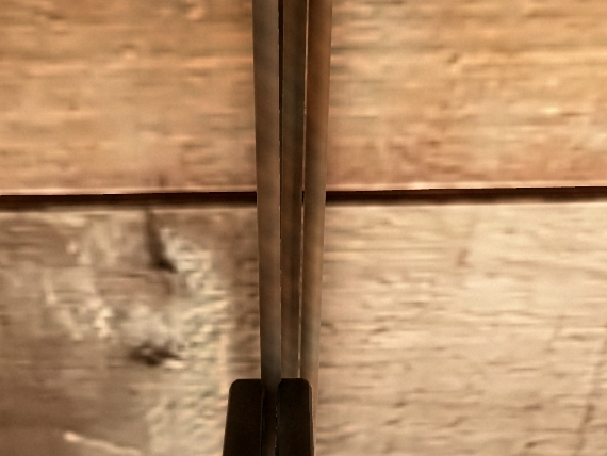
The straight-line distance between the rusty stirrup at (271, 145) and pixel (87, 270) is 5.5 centimeters.
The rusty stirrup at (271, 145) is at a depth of 10.1 centimeters.
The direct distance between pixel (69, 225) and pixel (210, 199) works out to 2.8 centimeters.
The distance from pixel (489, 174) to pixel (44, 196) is 8.5 centimeters.
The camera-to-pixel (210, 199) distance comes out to 13.0 centimeters.
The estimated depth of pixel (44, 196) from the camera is 13.2 centimeters.
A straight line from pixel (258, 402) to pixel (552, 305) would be 6.6 centimeters long.
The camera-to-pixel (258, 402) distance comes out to 11.7 centimeters.
